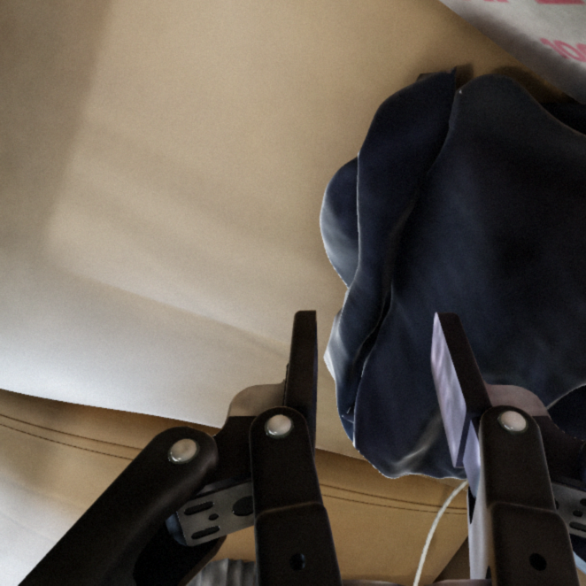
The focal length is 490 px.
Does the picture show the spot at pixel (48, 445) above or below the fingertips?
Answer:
below
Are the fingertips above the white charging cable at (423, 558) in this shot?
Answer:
yes
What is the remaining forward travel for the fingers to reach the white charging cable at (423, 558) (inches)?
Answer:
4.4 in
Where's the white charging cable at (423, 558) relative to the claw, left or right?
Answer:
right
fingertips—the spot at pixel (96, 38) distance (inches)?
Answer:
7.1 in
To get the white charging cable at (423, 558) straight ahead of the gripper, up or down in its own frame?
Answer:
down
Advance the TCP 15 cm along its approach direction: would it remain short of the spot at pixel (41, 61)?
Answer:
no
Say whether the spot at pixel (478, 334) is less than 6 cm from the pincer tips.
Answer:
yes
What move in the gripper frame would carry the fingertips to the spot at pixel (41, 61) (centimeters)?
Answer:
left 14.7 cm, then up 6.5 cm, then forward 11.9 cm
